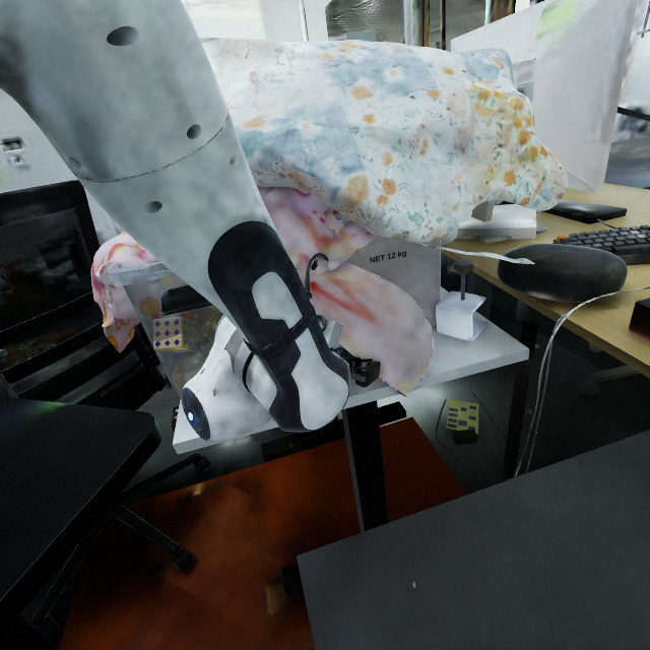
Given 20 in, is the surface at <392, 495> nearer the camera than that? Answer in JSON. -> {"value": false}
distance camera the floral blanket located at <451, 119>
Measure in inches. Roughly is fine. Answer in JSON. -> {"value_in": 20}
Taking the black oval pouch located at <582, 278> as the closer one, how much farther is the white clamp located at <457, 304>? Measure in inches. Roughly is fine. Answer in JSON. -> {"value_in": 5}
